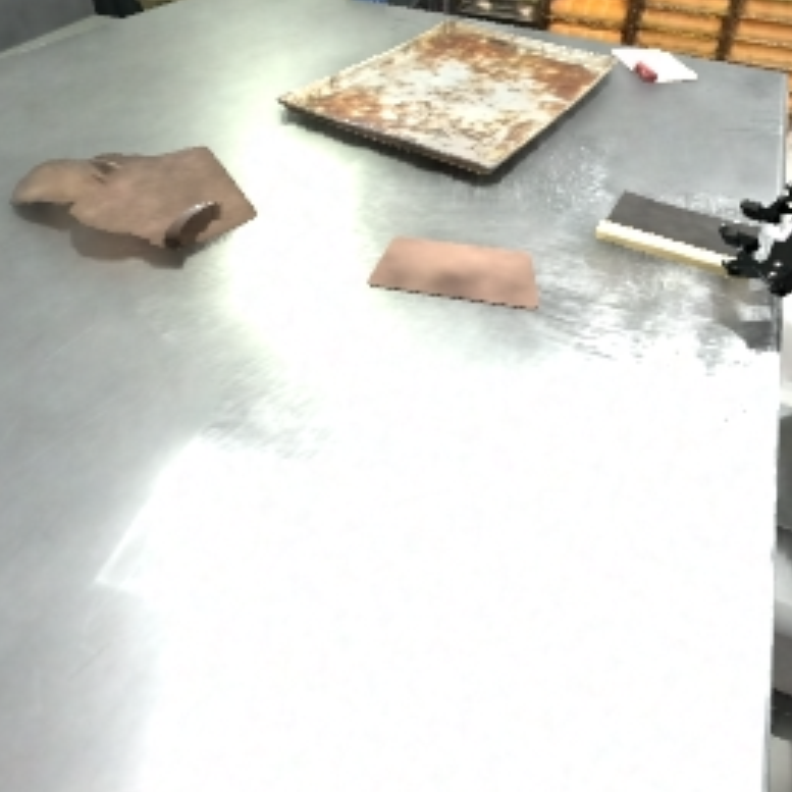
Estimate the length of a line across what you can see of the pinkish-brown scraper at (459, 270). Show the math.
Real span ≈ 14.5 cm
Endpoints: (381, 260), (534, 281)
Span in the image = sqrt((534 - 381)^2 + (281 - 260)^2) = 154 px
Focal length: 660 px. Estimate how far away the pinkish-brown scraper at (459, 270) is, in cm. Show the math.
Depth = focal length * real span / span in the image = 660 * 14.5 / 154 = 62.1 cm
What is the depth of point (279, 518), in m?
0.405
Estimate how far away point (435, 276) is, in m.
0.603
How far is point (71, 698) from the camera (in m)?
0.323
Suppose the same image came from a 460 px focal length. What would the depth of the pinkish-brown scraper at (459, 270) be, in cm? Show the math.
Depth = focal length * real span / span in the image = 460 * 14.5 / 154 = 43.3 cm
